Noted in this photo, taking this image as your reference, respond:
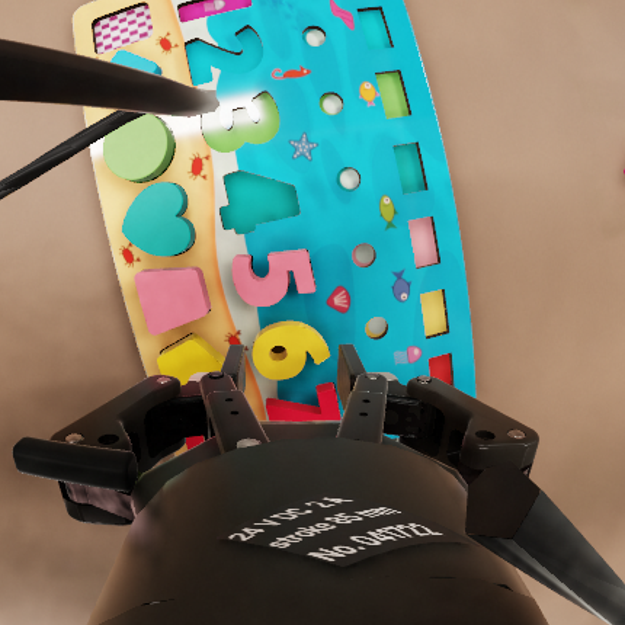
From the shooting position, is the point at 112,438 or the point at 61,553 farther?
the point at 61,553

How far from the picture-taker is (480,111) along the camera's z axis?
0.199 m

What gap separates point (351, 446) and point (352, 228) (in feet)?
0.498

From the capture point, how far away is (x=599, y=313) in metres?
0.235

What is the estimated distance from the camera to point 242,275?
19.5 centimetres

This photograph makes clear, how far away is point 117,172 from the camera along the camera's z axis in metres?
0.178

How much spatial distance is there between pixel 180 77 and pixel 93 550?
32.3 cm

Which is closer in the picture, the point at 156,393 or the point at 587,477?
the point at 156,393

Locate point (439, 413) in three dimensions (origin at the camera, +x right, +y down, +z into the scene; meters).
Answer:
(0.048, 0.038, 0.151)

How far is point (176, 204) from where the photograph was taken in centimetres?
18.4

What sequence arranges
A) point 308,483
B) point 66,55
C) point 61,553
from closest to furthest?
1. point 66,55
2. point 308,483
3. point 61,553

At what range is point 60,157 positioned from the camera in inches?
3.43

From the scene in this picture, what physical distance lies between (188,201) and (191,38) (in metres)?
0.085

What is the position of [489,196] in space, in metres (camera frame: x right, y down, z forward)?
(0.098, -0.061, 0.211)

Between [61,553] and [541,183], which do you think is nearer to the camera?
[541,183]

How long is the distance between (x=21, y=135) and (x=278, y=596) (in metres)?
0.251

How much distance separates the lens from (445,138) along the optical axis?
202 millimetres

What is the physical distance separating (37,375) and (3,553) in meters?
0.202

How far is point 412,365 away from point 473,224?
0.273 feet

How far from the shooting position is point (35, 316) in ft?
0.679

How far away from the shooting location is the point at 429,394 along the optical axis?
0.140 meters

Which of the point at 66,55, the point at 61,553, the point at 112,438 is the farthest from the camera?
the point at 61,553

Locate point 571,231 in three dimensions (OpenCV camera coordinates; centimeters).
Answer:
(16.0, -4.5, 22.0)
